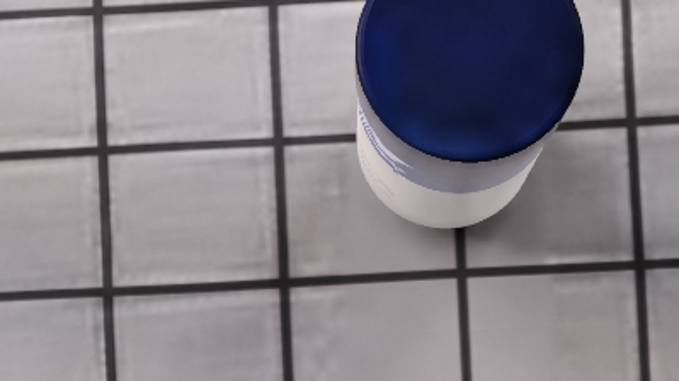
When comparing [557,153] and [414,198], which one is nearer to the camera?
[414,198]

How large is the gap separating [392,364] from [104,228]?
85 mm

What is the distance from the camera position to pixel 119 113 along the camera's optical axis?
0.805m

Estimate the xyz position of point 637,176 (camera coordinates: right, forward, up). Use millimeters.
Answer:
(80, 801, 4)

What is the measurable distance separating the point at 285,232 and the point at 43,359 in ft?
0.240

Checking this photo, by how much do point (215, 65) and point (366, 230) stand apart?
0.061 metres

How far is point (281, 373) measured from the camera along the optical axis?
2.612 feet

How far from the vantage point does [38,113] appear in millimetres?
805

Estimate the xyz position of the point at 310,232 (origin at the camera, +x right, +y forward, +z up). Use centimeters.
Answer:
(-0.8, 80.0, -1.1)

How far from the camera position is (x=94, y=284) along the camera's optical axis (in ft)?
2.618

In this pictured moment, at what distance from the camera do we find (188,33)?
80.6cm

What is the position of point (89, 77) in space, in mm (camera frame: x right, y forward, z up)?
(-68, 806, 31)

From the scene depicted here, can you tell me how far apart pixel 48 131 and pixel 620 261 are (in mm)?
157

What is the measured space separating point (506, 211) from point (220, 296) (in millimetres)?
80

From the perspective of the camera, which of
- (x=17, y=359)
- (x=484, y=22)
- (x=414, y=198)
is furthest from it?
(x=17, y=359)

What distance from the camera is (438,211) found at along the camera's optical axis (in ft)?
2.471

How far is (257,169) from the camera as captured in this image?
2.632 feet

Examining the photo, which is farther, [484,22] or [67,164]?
[67,164]

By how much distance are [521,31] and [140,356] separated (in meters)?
0.204

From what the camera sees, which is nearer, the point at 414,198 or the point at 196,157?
the point at 414,198

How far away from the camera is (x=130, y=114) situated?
80.5 centimetres

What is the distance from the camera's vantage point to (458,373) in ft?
2.611

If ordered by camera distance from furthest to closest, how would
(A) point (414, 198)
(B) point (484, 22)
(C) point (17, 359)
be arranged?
(C) point (17, 359)
(A) point (414, 198)
(B) point (484, 22)
